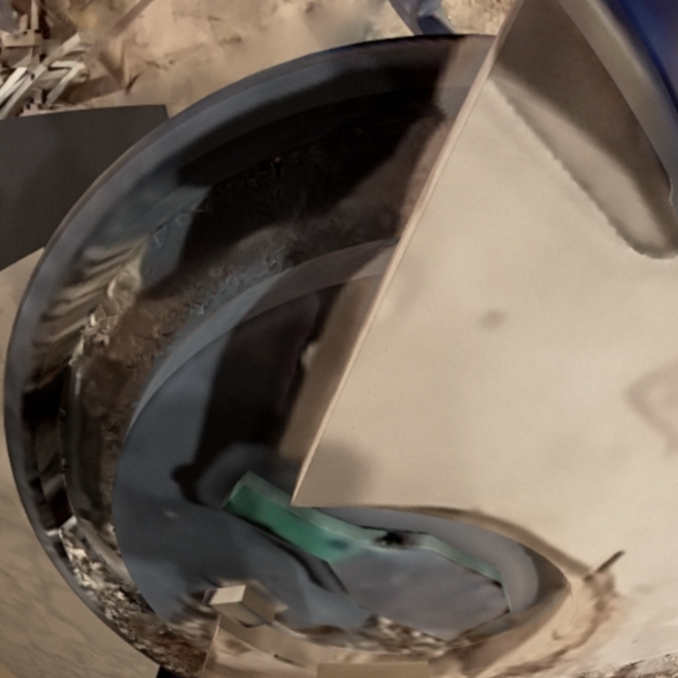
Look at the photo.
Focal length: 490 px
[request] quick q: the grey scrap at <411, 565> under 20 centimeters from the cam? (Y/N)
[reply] Y.
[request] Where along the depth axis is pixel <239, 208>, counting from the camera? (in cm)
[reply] Roughly 10.5 centimeters.
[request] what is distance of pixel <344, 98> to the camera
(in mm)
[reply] The depth is 84 millimeters.
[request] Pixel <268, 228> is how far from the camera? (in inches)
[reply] 4.2 inches, roughly.
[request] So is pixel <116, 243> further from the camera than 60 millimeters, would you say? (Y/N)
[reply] Y.
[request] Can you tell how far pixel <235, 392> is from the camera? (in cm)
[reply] Its depth is about 11.1 centimeters.
